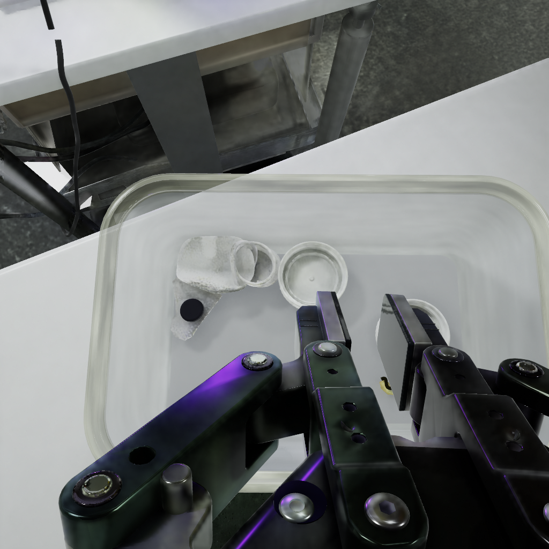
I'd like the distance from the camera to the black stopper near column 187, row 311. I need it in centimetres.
22.2 cm
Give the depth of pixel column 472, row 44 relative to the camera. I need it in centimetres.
128.8 cm
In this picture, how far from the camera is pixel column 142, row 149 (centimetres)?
100.8 cm
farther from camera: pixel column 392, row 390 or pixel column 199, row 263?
Pixel column 199, row 263
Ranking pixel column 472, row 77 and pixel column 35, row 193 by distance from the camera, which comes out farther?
Pixel column 472, row 77
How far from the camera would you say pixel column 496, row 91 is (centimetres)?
25.7 cm
